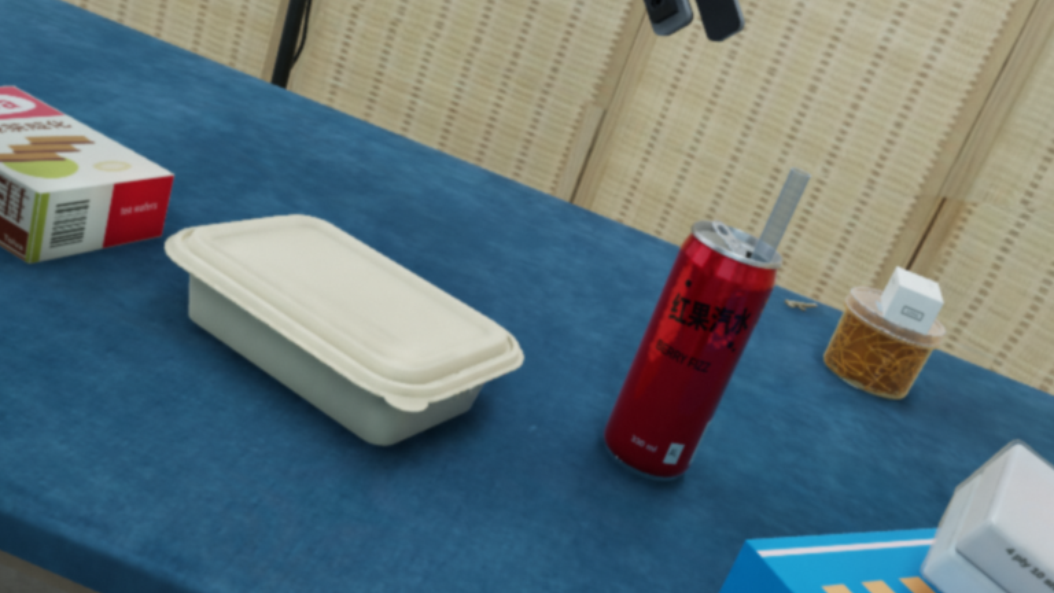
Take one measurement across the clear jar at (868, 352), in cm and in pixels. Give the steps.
True size ≈ 7.6 cm
Edge pixels: (833, 336), (916, 376)
Size in pixels = sqrt((916 - 833)^2 + (376 - 336)^2) = 92 px
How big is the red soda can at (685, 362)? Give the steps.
True size ≈ 15.4 cm
Edge pixels: (638, 474), (742, 230)
Size in pixels = sqrt((742 - 638)^2 + (474 - 230)^2) = 265 px
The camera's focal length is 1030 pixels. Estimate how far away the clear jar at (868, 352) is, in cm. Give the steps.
Depth = focal length * true size / size in pixels = 1030 * 7.6 / 92 = 85.1 cm
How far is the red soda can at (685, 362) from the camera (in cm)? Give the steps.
Depth = focal length * true size / size in pixels = 1030 * 15.4 / 265 = 59.9 cm
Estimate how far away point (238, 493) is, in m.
0.469
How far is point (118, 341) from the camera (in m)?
0.548
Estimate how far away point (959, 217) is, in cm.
138.6
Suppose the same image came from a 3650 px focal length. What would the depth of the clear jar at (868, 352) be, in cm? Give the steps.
Depth = focal length * true size / size in pixels = 3650 * 7.6 / 92 = 301.5 cm
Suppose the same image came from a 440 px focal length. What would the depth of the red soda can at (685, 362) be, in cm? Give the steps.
Depth = focal length * true size / size in pixels = 440 * 15.4 / 265 = 25.6 cm
